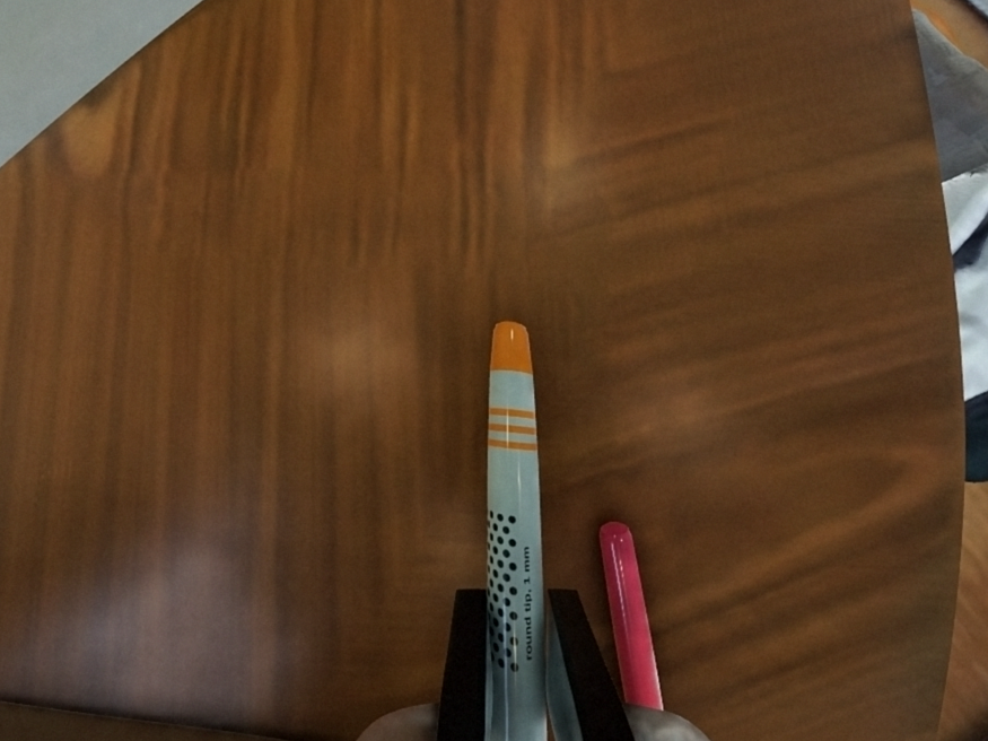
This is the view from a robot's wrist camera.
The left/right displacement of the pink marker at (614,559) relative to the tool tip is 0.029 m right.
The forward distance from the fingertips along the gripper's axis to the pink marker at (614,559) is 0.019 m.
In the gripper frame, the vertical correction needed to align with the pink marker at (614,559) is 0.005 m up.
